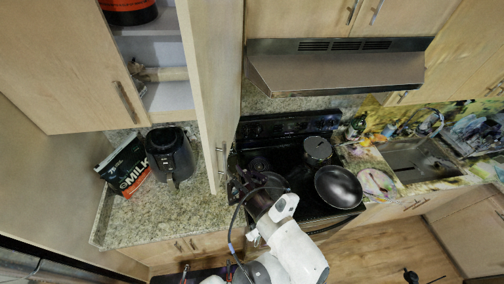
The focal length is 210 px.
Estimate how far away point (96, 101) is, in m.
0.770
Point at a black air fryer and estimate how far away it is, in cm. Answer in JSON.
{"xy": [165, 141], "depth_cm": 118.6}
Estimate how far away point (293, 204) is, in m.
0.497
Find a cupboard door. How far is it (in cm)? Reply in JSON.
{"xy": [203, 51], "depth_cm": 36.4}
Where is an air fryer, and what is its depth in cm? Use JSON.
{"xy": [170, 176], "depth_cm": 123.4}
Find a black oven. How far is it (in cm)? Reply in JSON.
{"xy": [335, 225], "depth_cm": 129.7}
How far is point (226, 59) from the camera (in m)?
0.530
